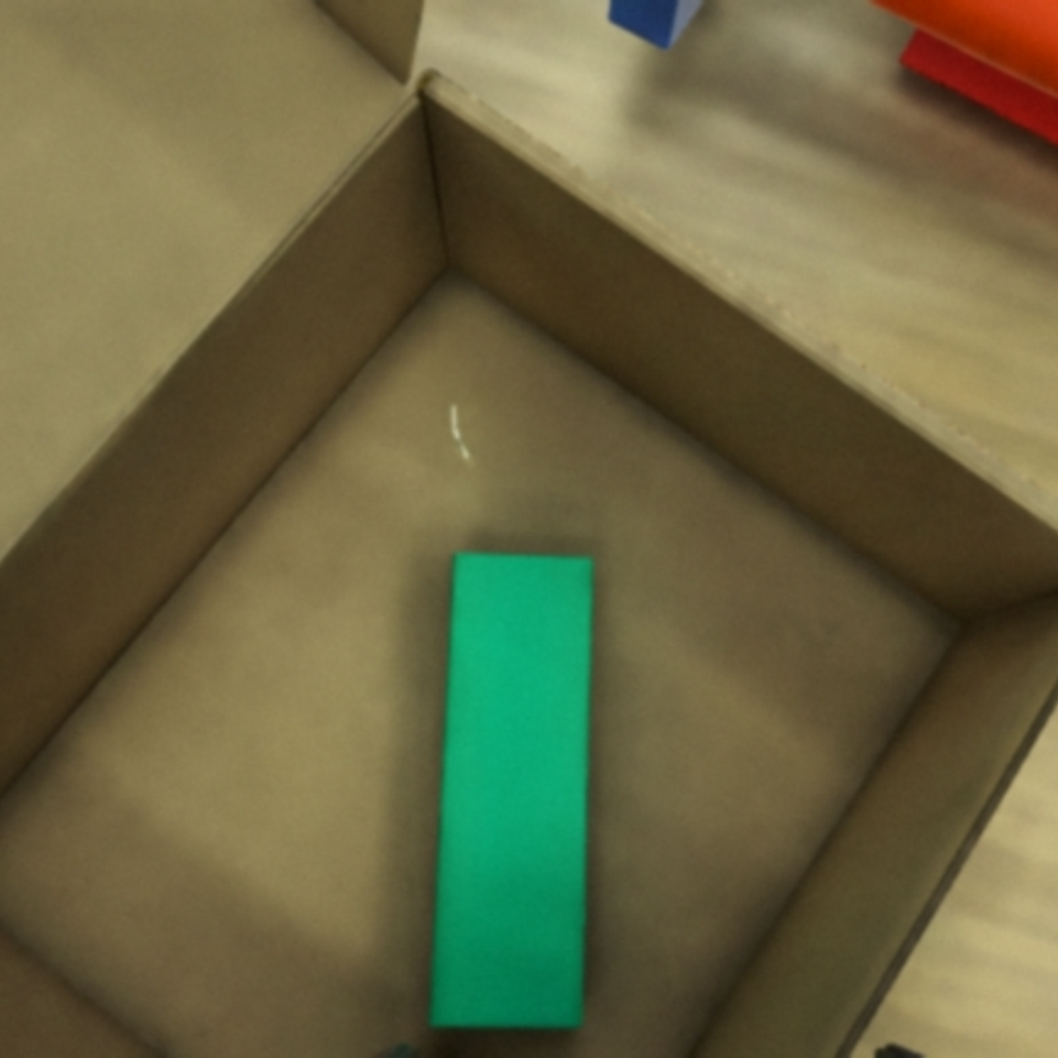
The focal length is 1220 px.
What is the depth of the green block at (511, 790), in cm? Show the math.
True span ~ 8.9 cm
Edges: (505, 1028), (518, 556)
Span in pixels = sqrt((518 - 505)**2 + (1028 - 556)**2) = 472 px
Depth = focal length * true span / span in pixels = 1220 * 8.9 / 472 = 23.0 cm
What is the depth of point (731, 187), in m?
0.291
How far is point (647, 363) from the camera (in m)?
0.254
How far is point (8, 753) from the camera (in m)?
0.234
